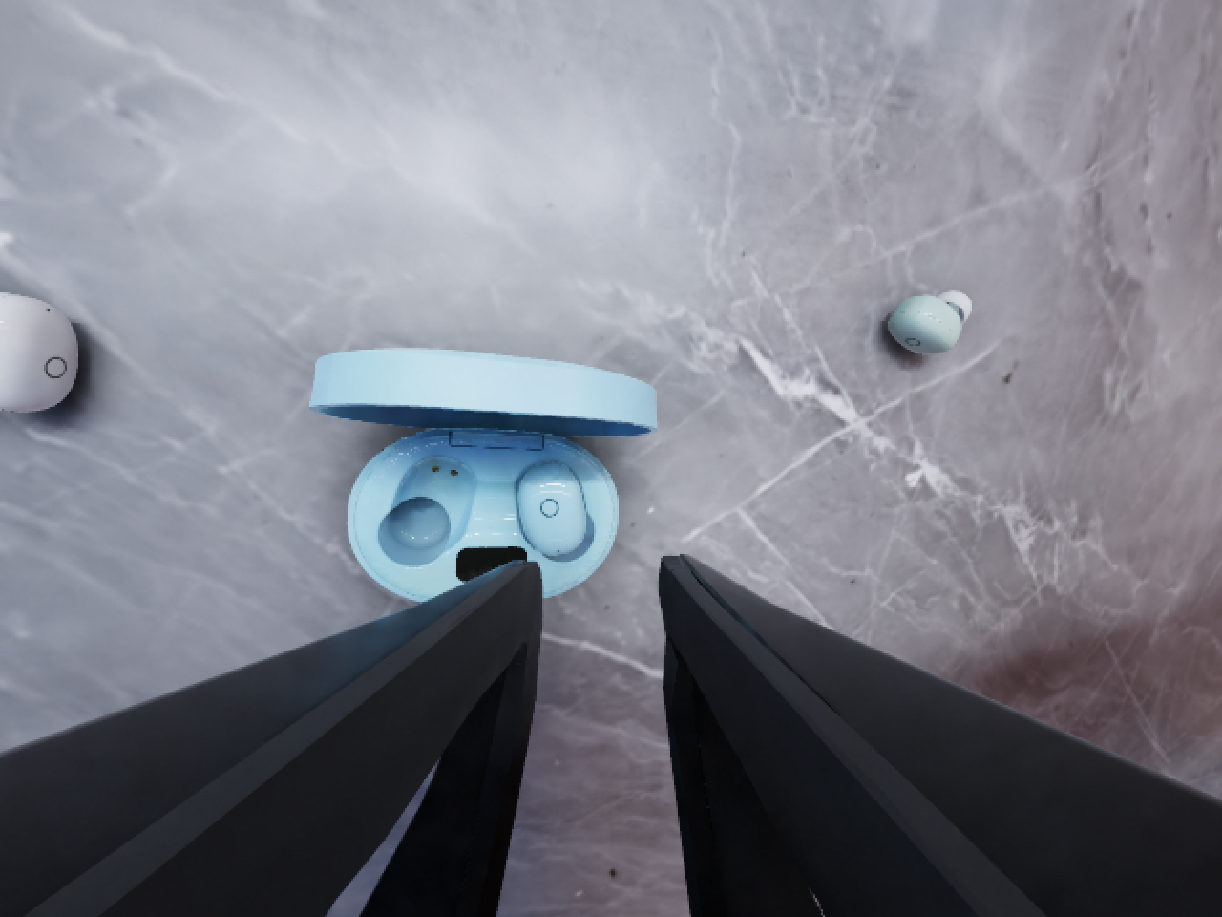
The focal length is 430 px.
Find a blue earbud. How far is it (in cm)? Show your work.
Position in the image: (562, 512)
Endpoints: (543, 464), (560, 553)
Span in pixels = sqrt((560 - 543)^2 + (553 - 464)^2) = 91 px
Real span: about 2.1 cm
Depth = focal length * real span / span in pixels = 430 * 2.1 / 91 = 9.9 cm
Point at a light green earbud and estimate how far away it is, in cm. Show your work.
Position in the image: (921, 331)
Endpoints: (899, 305), (960, 332)
Span in pixels = sqrt((960 - 899)^2 + (332 - 305)^2) = 67 px
Real span: about 1.9 cm
Depth = focal length * real span / span in pixels = 430 * 1.9 / 67 = 12.2 cm
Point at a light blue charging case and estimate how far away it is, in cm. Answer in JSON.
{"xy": [455, 499], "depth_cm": 10.1}
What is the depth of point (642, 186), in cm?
11.3
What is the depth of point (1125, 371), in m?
0.179
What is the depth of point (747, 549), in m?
0.140
